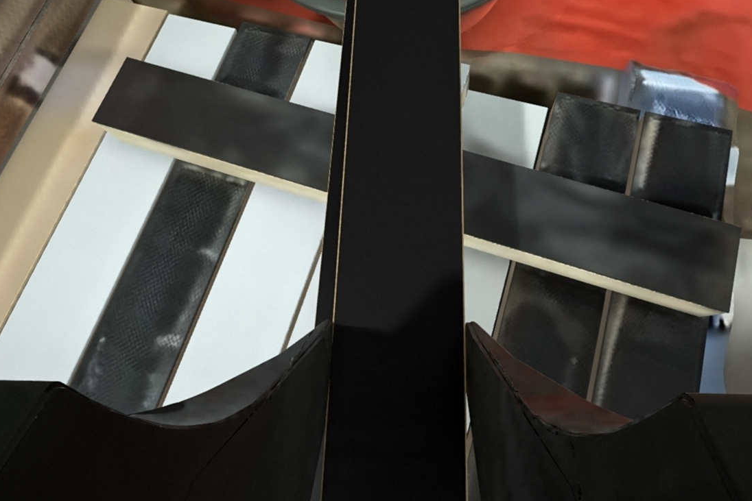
- How far forward along the gripper's axis does the dark grey slat at (x=650, y=248) sit relative to the gripper's fingertips?
[A] 2.8cm
[B] 11.9cm
[C] 24.7cm
[D] 5.7cm
- D
- Where is the dark grey slat at (x=650, y=248) left-right relative to the gripper fingers, and how far?
[A] 10.5cm right
[B] 10.5cm left
- A
